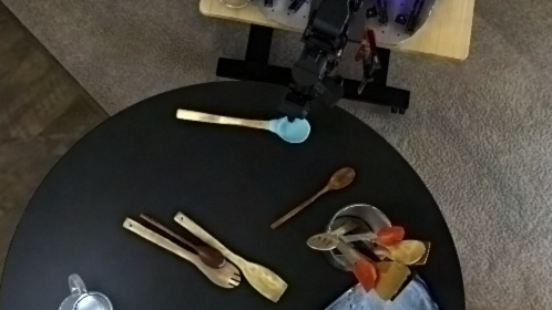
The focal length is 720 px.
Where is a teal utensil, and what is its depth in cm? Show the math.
Location: (283, 127)
Endpoints: (176, 115), (309, 132)
Size in the image = sqrt((309 - 176)^2 + (132 - 115)^2) = 134 px
Real size: about 29.9 cm
Distance from the camera = focal length * real size / size in the image = 720 * 29.9 / 134 = 160.7 cm
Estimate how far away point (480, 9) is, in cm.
263.6
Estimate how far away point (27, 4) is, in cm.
256.8
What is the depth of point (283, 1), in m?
1.820
